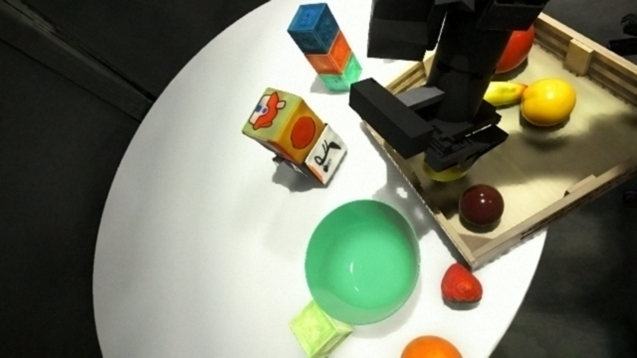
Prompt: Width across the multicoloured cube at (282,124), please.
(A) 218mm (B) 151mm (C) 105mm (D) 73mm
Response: C

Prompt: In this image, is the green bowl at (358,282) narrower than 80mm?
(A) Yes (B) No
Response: B

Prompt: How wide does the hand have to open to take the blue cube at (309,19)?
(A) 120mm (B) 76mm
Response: B

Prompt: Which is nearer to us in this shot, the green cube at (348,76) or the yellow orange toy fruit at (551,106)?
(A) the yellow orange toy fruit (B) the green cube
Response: A

